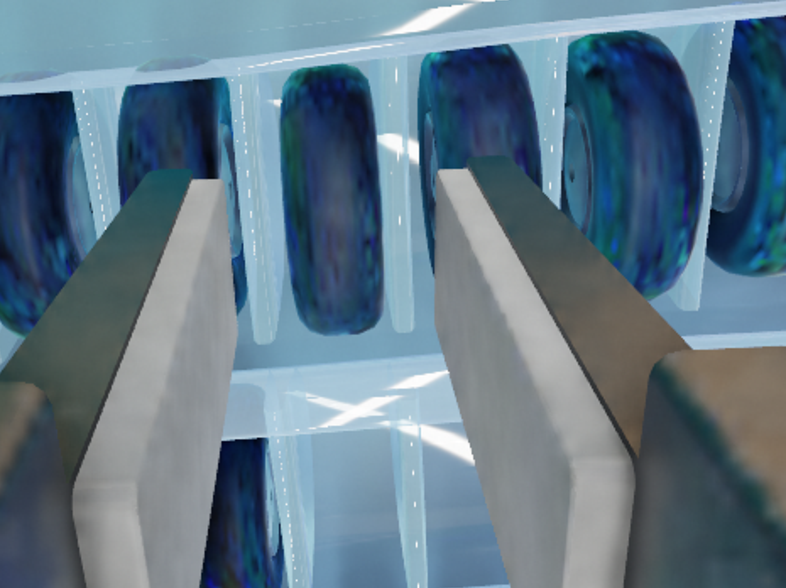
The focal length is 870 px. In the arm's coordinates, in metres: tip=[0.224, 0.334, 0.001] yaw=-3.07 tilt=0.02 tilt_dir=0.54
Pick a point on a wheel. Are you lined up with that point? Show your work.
Wheel: at (325, 215)
Going straight down, the gripper lands at: (331, 147)
Error right in the picture ≈ -0.001 m
Error up in the picture ≈ -0.009 m
Picture right, in the arm's axes = (cos(yaw), sin(yaw)) = (cos(-3.07), sin(-3.07)) = (-0.997, -0.072)
Picture up, in the arm's axes = (-sin(yaw), cos(yaw)) = (0.072, -0.997)
Move = error right * picture right + error up * picture up = -0.001 * (-0.997, -0.072) + (-0.009) * (0.072, -0.997) = (0.000, 0.009) m
Goal = tip + move = (0.224, 0.334) + (0.000, 0.009) = (0.224, 0.343) m
Distance to move = sqrt(0.000^2 + 0.009^2) = 0.009 m
Lined up (within 0.02 m)? 0.009 < 0.02, so yes
